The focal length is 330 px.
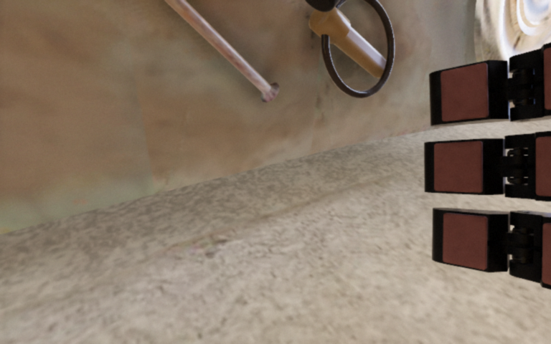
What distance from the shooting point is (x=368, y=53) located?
0.161 meters

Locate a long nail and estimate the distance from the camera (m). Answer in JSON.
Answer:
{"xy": [201, 28], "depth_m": 0.114}

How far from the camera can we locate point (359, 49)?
0.156m

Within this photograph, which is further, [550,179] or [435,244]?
[435,244]

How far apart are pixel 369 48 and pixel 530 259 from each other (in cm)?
11.8

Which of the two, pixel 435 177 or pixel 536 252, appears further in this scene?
pixel 435 177

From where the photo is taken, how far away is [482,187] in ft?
0.492

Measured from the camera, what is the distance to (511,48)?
0.235m

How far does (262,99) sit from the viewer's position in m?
0.148

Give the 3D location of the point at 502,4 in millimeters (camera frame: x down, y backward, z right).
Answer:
(-99, -196, 135)

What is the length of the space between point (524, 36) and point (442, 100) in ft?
0.468

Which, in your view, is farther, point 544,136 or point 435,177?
point 435,177

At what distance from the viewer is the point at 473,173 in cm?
15.1

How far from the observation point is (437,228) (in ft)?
0.531

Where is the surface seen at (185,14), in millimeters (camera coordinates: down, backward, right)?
(-52, -109, -30)

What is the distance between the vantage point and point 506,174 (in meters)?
0.149
